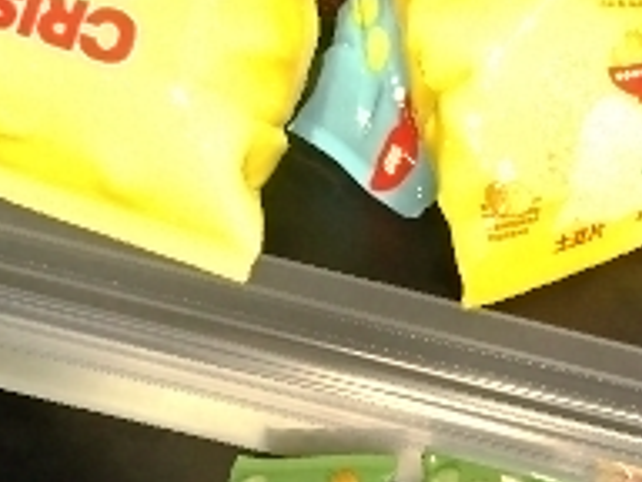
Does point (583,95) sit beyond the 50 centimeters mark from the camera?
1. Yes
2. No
2
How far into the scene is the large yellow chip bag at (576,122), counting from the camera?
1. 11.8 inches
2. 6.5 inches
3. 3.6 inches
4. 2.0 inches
1
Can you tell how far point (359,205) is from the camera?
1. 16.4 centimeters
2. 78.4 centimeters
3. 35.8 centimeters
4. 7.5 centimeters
3
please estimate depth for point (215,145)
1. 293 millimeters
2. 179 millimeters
1
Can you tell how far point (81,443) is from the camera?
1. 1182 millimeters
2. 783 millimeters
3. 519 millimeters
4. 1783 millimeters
2
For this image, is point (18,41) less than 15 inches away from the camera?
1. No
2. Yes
2
